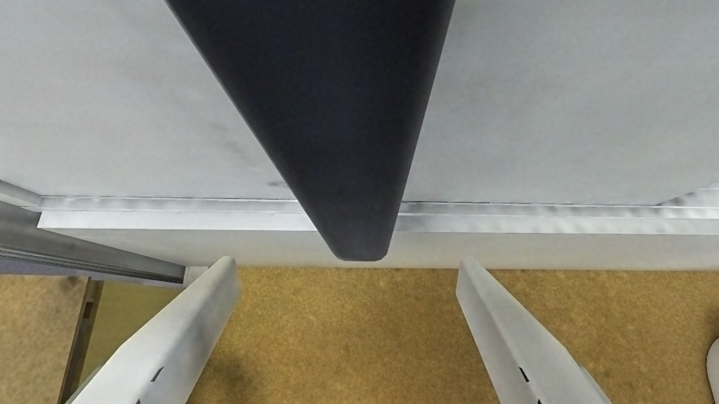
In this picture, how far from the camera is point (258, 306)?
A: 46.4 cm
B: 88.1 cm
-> A: 46.4 cm
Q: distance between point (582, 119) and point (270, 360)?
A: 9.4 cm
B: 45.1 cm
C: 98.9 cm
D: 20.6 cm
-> B: 45.1 cm
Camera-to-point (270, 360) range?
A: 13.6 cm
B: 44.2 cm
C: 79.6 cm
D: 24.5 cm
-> B: 44.2 cm
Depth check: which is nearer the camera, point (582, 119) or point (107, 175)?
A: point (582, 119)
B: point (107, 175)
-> A: point (582, 119)
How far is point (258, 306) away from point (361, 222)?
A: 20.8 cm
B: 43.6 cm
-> B: 43.6 cm
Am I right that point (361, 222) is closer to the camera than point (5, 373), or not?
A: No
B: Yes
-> B: Yes
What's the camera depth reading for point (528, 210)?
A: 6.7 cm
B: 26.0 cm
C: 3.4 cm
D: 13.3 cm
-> B: 26.0 cm
